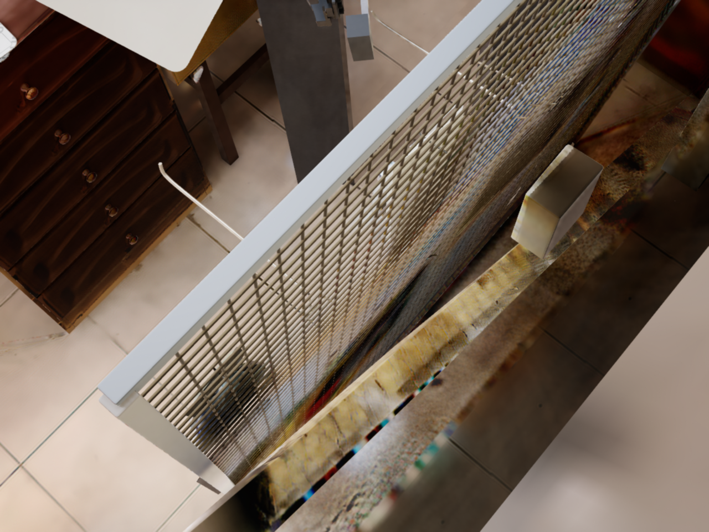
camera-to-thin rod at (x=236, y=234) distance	3.1 ft
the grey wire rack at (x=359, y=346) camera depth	4.8 ft
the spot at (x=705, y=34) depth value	6.8 ft
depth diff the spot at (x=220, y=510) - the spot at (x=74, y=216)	-2.9 ft
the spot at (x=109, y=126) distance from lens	5.7 ft
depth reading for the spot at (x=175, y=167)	6.6 ft
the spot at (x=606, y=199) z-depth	5.6 ft
